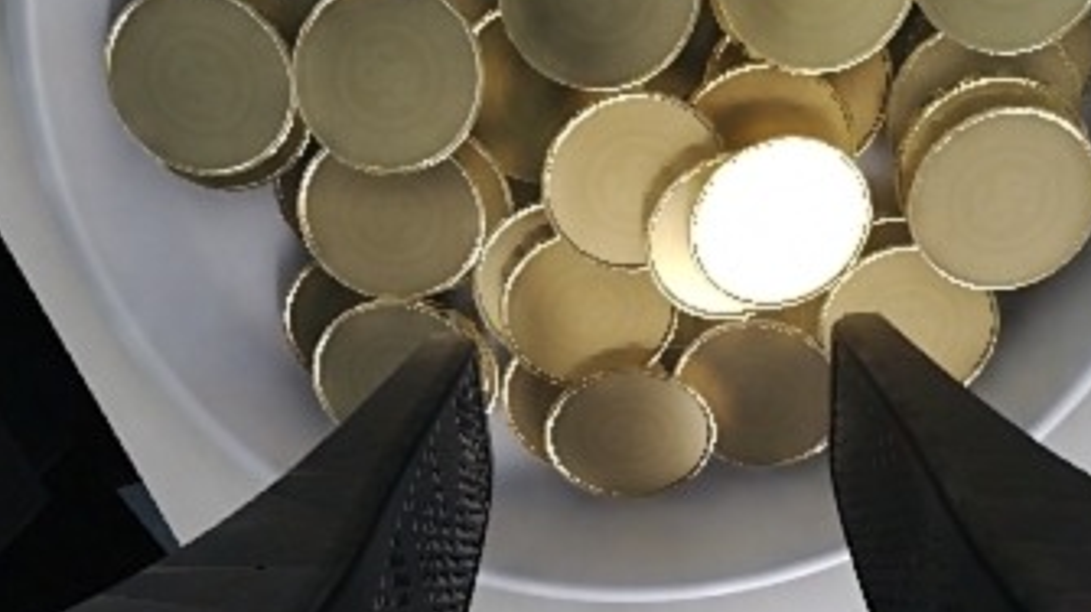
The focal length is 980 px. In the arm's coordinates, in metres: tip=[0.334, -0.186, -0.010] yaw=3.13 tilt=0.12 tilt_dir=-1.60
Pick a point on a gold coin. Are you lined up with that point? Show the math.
Gold coin: at (1030, 174)
Going straight down, the gripper lands at: (651, 241)
Error right in the picture ≈ 0.066 m
Error up in the picture ≈ 0.008 m
Picture right, in the arm's axes = (cos(yaw), sin(yaw)) = (cos(3.13), sin(3.13)) = (-1.000, 0.012)
Picture up, in the arm's axes = (-sin(yaw), cos(yaw)) = (-0.012, -1.000)
Move = error right × picture right + error up × picture up = 0.066 × (-1.000, 0.012) + 0.008 × (-0.012, -1.000) = (-0.066, -0.007) m
New position = tip + move = (0.334, -0.186) + (-0.066, -0.007) = (0.268, -0.193) m
Distance to move = √((-0.066)² + (-0.007)²) = 0.066 m
Lined up (within 0.02 m)? 0.066 ≥ 0.02, so no
